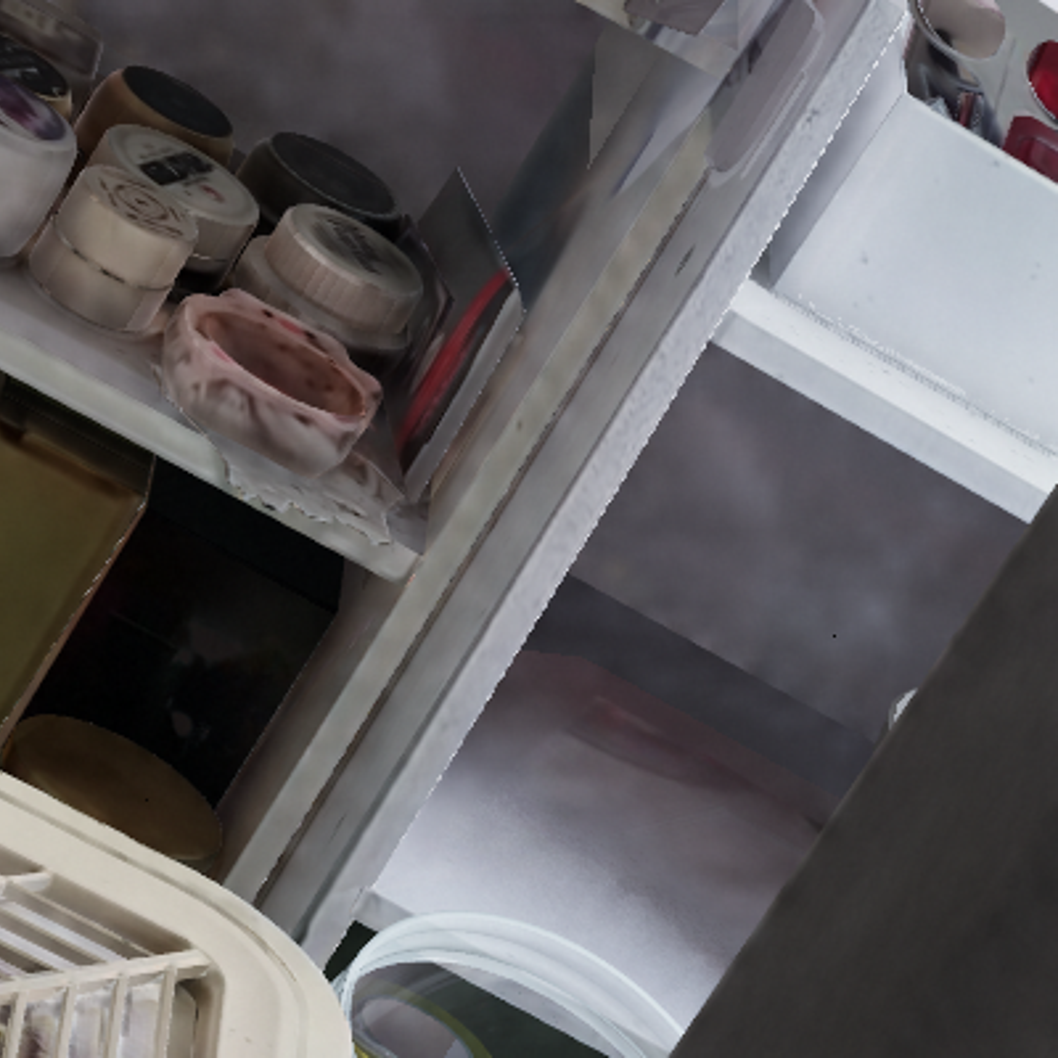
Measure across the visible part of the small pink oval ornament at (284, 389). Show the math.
Physical span ≈ 4.4 cm
Edges: (165, 328), (363, 430)
Apparent span = sqrt((363 - 165)^2 + (430 - 328)^2) = 223 px
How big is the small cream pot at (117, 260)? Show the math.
Physical span ≈ 2.8 cm
Edges: (55, 214), (173, 285)
Apparent span = sqrt((173 - 55)^2 + (285 - 214)^2) = 138 px
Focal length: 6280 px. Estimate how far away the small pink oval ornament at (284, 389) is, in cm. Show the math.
Distance from the camera = focal length * physical span / apparent span = 6280 * 4.4 / 223 = 123.9 cm
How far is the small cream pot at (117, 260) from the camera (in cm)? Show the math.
Distance from the camera = focal length * physical span / apparent span = 6280 * 2.8 / 138 = 127.4 cm
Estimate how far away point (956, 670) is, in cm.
53.3
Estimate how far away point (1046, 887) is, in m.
0.482
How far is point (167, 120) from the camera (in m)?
1.317
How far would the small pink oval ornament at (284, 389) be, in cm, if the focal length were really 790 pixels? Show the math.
Distance from the camera = focal length * physical span / apparent span = 790 * 4.4 / 223 = 15.6 cm
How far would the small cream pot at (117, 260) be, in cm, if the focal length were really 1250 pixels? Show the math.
Distance from the camera = focal length * physical span / apparent span = 1250 * 2.8 / 138 = 25.4 cm
